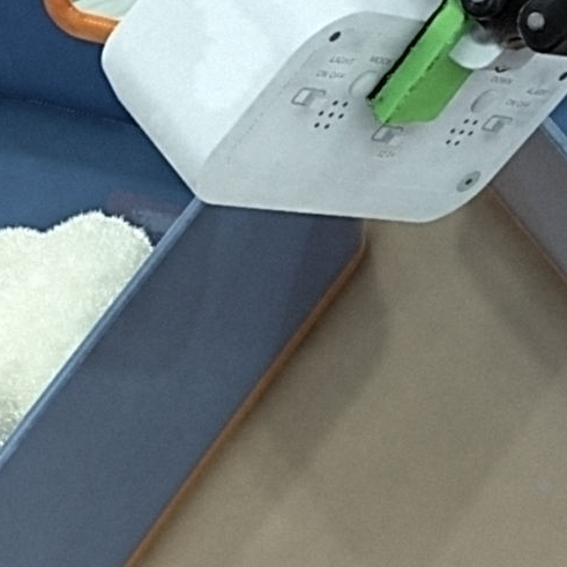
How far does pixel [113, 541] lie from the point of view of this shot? Around 1021 mm
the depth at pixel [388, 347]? Around 1087 mm
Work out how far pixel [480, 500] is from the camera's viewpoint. Around 1030 mm
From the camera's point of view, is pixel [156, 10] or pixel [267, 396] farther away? Pixel [267, 396]
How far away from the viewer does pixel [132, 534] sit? Around 1030 mm
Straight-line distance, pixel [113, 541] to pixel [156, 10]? Around 235 mm
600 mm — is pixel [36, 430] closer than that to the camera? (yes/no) No
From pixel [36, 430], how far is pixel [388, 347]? Around 164 mm
